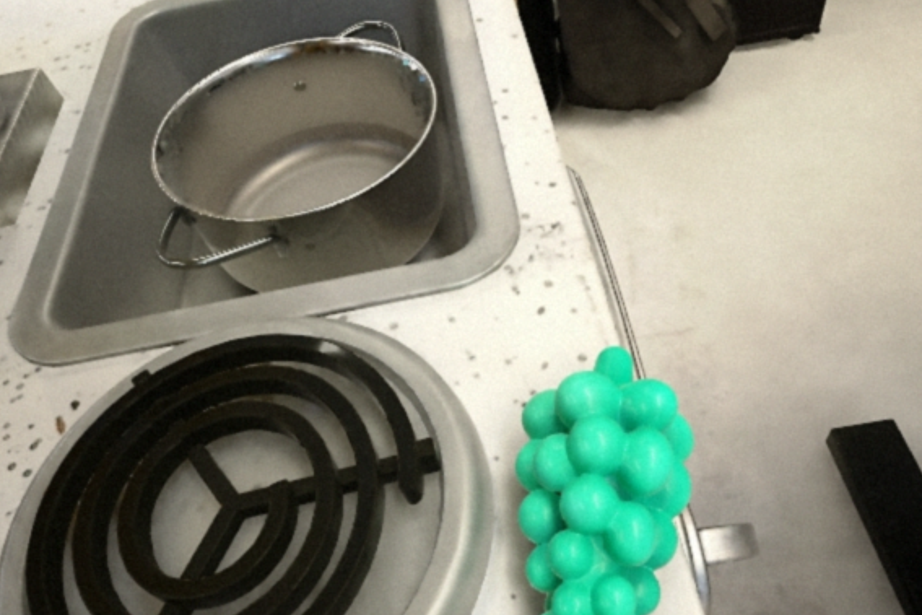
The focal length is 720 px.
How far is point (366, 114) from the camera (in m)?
0.39
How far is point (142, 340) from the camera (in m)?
0.24
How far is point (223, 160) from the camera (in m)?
0.37
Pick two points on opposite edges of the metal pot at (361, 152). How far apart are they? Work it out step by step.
Actual size ~ 12.2 cm
Edges: (161, 187), (435, 133)
Size in pixels = sqrt((435 - 161)**2 + (187 - 133)**2) = 279 px
